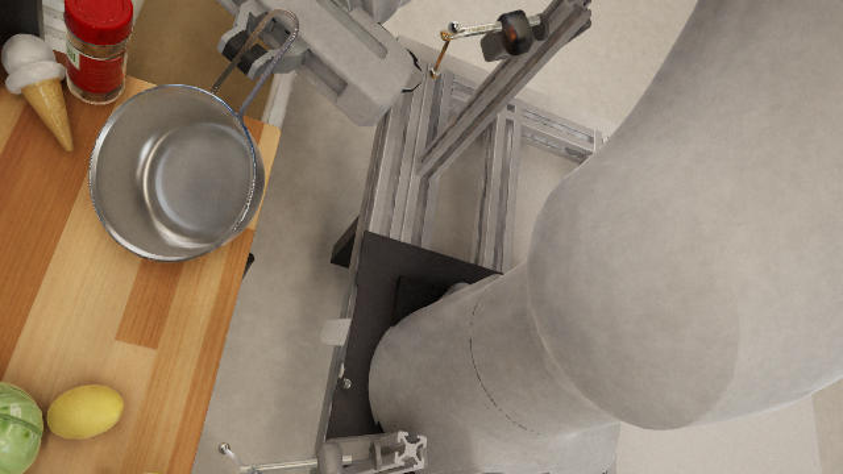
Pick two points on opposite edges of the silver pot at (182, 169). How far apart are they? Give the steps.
Actual size ≈ 10.7 cm
Edge pixels: (177, 84), (256, 213)
Size in pixels = √((256 − 177)² + (213 − 84)²) = 151 px
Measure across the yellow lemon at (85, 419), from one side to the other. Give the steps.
Actual size ≈ 3.4 cm
Edge pixels: (85, 386), (85, 438)
Size in pixels = 438 − 386 = 52 px
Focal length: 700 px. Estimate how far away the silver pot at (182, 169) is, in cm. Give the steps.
Distance = focal length × actual size / size in pixels = 700 × 10.7 / 151 = 49.6 cm
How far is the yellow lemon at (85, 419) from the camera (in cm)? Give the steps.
Distance = focal length × actual size / size in pixels = 700 × 3.4 / 52 = 45.8 cm
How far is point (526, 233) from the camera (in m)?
0.715
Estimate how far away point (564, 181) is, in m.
0.249
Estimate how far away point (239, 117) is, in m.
0.490
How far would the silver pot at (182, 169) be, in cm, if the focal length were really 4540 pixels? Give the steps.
Distance = focal length × actual size / size in pixels = 4540 × 10.7 / 151 = 321.7 cm
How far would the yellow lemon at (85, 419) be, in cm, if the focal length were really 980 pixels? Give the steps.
Distance = focal length × actual size / size in pixels = 980 × 3.4 / 52 = 64.1 cm
